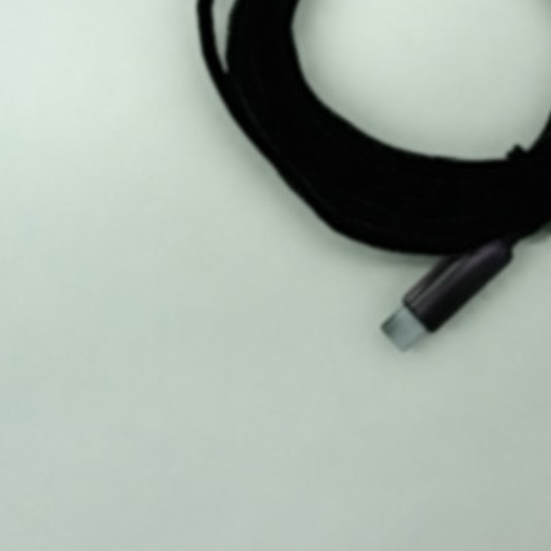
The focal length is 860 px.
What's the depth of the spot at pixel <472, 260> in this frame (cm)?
19.6 cm.
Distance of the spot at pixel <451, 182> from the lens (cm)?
19.1 cm.
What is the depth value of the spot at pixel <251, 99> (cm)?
18.8 cm.
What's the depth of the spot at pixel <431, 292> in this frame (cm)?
19.7 cm.
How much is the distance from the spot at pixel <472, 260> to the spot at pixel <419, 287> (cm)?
1.3 cm.
